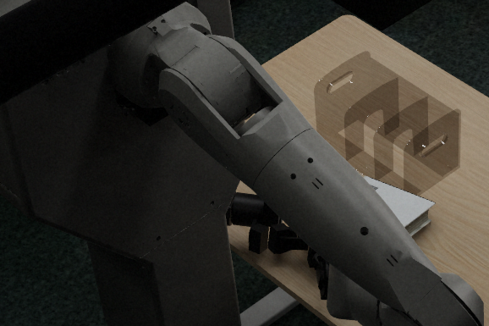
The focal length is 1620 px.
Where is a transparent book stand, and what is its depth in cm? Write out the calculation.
Pixel: (426, 151)
Endpoints: (317, 82), (455, 170)
Size in the image = sqrt((455 - 317)^2 + (170 - 82)^2) = 164 px
True size ≈ 29.8 cm
Depth = focal length * true size / size in the image = 1620 * 29.8 / 164 = 294.4 cm
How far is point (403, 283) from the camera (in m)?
2.041
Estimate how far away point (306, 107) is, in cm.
311.4
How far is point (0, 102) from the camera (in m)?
0.817
